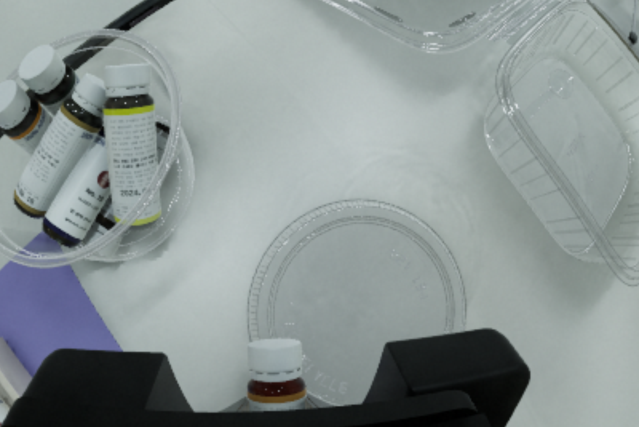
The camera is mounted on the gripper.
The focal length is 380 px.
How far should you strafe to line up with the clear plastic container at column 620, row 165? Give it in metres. right 0.284
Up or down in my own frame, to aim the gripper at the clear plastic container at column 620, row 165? up
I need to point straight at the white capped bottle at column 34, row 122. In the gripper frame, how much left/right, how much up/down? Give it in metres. left 0.117, up 0.113
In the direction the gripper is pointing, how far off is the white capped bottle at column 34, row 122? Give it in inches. 2.4
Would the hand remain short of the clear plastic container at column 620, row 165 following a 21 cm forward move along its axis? No
